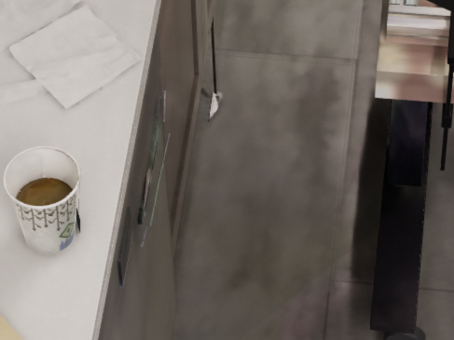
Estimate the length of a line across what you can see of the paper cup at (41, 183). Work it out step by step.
Actual size ≈ 13.2 cm
Endpoints: (41, 146), (41, 253)
Size in pixels = 253 - 146 = 107 px
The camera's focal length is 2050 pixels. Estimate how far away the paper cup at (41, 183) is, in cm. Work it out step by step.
Distance from the camera = focal length × actual size / size in pixels = 2050 × 13.2 / 107 = 252.9 cm
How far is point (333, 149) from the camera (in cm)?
358.9
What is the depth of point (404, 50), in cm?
275.1
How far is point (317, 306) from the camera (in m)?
3.385
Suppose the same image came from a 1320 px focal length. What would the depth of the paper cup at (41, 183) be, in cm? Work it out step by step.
Distance from the camera = focal length × actual size / size in pixels = 1320 × 13.2 / 107 = 162.8 cm
